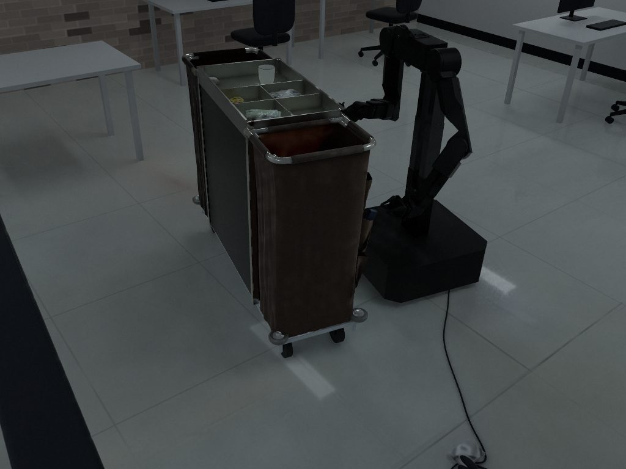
Q1. Can you see whether the spot at pixel (290, 231) or the spot at pixel (410, 250) is farther from the camera?
A1. the spot at pixel (410, 250)

Q2. Can you see whether the housekeeping cart located at (304, 199) or the spot at pixel (287, 71) is farther from the camera?
A2. the spot at pixel (287, 71)

Q3. How far away does the spot at pixel (337, 250) sit from the point where this was shot?
A3. roughly 2.45 meters

Q4. What is the distance between the spot at pixel (287, 71) and the housekeeping cart located at (304, 199), measured point to point?
A4. roughly 0.99 meters

Q5. Give the depth of the spot at pixel (228, 129) relative to the camera.
A5. roughly 2.61 meters

Q6. what depth is the spot at pixel (260, 249) at
A6. roughly 2.55 meters

